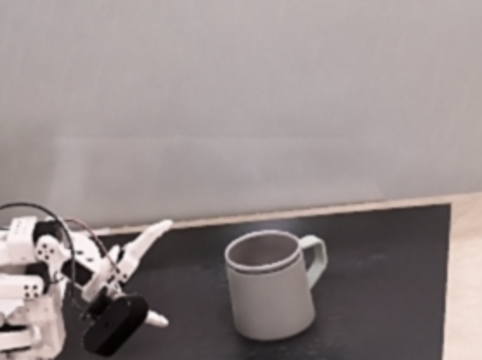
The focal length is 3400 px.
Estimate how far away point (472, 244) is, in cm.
399.3
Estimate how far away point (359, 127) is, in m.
4.077
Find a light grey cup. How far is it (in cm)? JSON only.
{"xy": [255, 286], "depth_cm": 383.0}
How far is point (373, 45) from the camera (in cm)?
402.2
